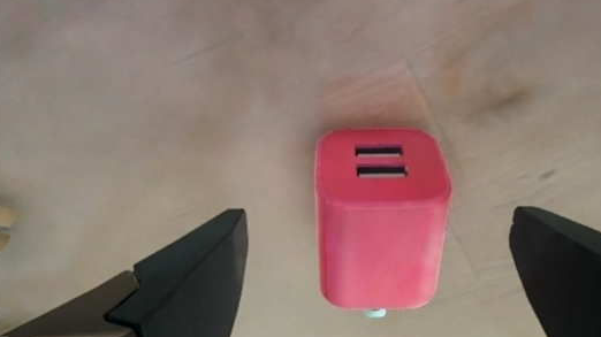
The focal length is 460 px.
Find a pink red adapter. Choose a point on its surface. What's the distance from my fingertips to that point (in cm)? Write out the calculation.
Where the fingertips would meet: pixel (382, 232), depth ≈ 10.9 cm
Pink red adapter: pixel (392, 267), depth ≈ 11.5 cm
Forward = object depth − fingertip depth = 11.5 − 10.9 = 0.6 cm
Right of the fingertips ≈ 0.3 cm
Down from the fingertips ≈ 1.0 cm
Total distance = √(forward² + right² + down²) = √(0.6² + 0.3² + 1.0²) = 1.2 cm
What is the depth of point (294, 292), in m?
0.172
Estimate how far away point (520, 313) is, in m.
0.181
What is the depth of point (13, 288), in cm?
16.7
